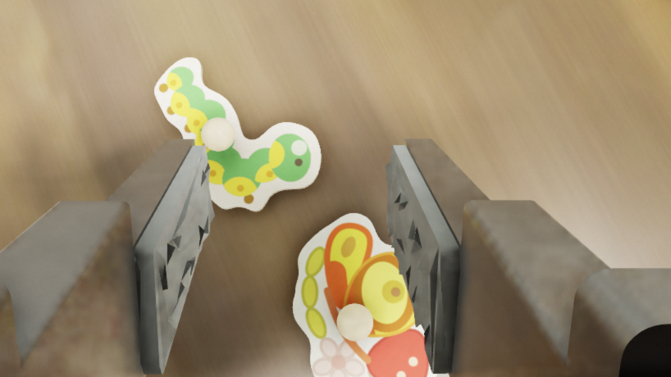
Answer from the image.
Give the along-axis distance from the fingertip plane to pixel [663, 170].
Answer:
approx. 13.5 cm
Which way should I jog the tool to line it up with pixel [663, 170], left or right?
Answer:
right
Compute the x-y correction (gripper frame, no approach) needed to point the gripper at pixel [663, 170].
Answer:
13.4 cm right; 4.2 cm down
